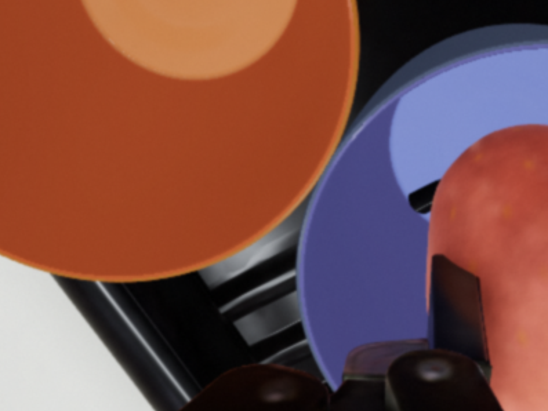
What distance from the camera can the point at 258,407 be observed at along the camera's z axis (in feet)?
0.391

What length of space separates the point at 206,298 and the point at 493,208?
0.380 feet

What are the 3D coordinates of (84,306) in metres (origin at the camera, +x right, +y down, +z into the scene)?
(-0.041, 0.022, 0.236)

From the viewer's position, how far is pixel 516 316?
0.505 feet

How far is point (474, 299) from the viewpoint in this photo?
151 millimetres

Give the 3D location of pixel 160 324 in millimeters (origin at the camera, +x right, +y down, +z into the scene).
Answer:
(-24, 26, 236)

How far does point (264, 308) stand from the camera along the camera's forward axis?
26.3 cm

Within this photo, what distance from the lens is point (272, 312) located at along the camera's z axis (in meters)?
0.263

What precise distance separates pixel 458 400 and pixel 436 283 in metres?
0.039

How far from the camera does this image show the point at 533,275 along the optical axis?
0.503 feet

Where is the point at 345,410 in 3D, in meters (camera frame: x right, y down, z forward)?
(0.009, 0.025, 0.128)

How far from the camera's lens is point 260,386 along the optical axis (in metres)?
0.124

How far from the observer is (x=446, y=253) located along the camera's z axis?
0.547ft

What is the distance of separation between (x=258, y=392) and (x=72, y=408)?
169mm

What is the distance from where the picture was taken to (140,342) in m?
0.235
